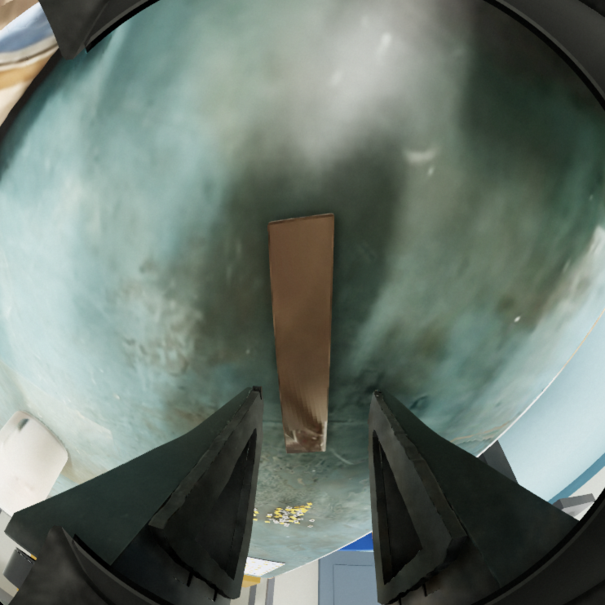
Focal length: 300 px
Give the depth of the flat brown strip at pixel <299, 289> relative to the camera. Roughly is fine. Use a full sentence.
In this image, the depth of the flat brown strip at pixel <299, 289> is roughly 9 cm.

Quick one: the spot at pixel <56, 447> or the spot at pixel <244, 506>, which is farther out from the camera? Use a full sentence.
Seen from the camera, of the spot at pixel <244, 506> and the spot at pixel <56, 447> the further one is the spot at pixel <56, 447>.

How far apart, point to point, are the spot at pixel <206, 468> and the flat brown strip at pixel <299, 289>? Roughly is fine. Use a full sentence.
The distance separating the spot at pixel <206, 468> and the flat brown strip at pixel <299, 289> is roughly 5 cm.

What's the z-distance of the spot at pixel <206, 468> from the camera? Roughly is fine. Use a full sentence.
The distance from the camera to the spot at pixel <206, 468> is 5 cm.

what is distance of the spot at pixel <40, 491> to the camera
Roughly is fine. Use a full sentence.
The spot at pixel <40, 491> appears at a camera distance of 12 cm.

